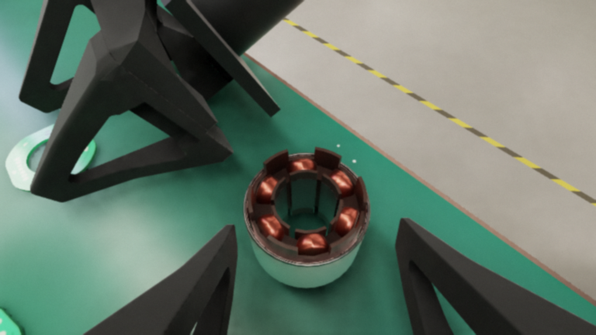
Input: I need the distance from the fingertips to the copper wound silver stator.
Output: 21 mm
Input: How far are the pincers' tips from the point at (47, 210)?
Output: 128 mm
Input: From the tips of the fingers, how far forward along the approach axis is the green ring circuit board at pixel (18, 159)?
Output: 56 mm
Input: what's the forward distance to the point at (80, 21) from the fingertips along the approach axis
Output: 167 mm
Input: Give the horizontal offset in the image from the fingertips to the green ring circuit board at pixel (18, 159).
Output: left by 148 mm
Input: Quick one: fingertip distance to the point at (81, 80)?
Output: 95 mm
